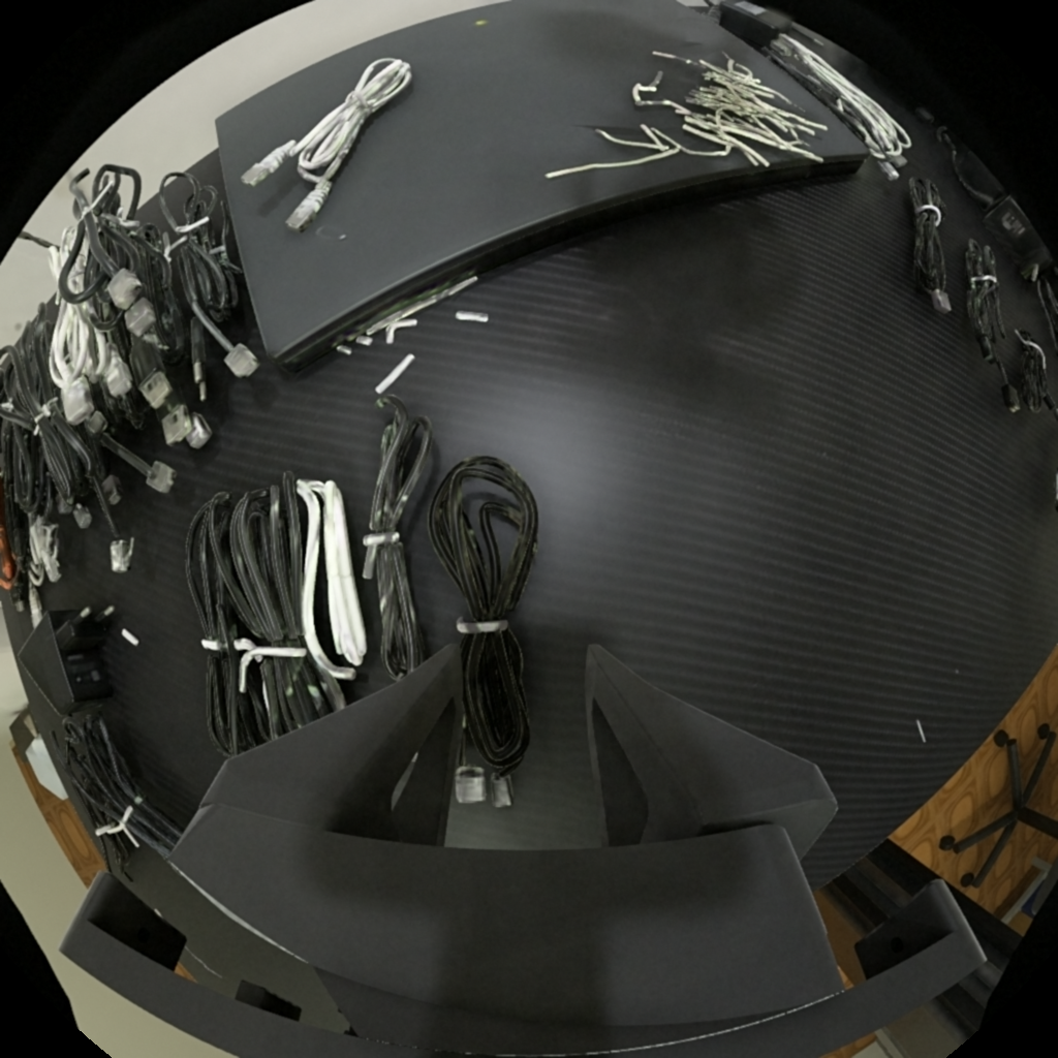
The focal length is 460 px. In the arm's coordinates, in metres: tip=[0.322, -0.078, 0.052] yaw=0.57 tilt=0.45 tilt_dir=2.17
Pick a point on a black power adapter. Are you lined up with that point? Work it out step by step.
Black power adapter: at (64, 661)
Going straight down, the gripper lands at: (527, 636)
Gap right in the image ~ -0.234 m
Gap up in the image ~ -0.028 m
Image right, in the arm's axes = (cos(yaw), sin(yaw)) = (cos(0.57), sin(0.57)) = (0.842, 0.540)
Image up, in the arm's axes = (-sin(yaw), cos(yaw)) = (-0.540, 0.842)
Move = gap right * image right + gap up * image up = -0.234 * (0.842, 0.540) + (-0.028) * (-0.540, 0.842) = (-0.182, -0.150) m
New position = tip + move = (0.322, -0.078) + (-0.182, -0.150) = (0.140, -0.228) m
Distance to move = sqrt((-0.182)**2 + (-0.150)**2) = 0.236 m
Lined up (within 0.02 m)? 0.236 >= 0.02, so no
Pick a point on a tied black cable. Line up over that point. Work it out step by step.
Tied black cable: at (391, 554)
Going straight down, the gripper lands at: (527, 636)
Gap right in the image ~ -0.046 m
Gap up in the image ~ 0.030 m
Image right, in the arm's axes = (cos(yaw), sin(yaw)) = (cos(0.57), sin(0.57)) = (0.842, 0.540)
Image up, in the arm's axes = (-sin(yaw), cos(yaw)) = (-0.540, 0.842)
Move = gap right * image right + gap up * image up = -0.046 * (0.842, 0.540) + 0.030 * (-0.540, 0.842) = (-0.055, 0.000) m
New position = tip + move = (0.322, -0.078) + (-0.055, 0.000) = (0.267, -0.078) m
Distance to move = sqrt((-0.055)**2 + 0.000**2) = 0.055 m
Lined up before moving (within 0.02 m)? 0.055 >= 0.02, so no
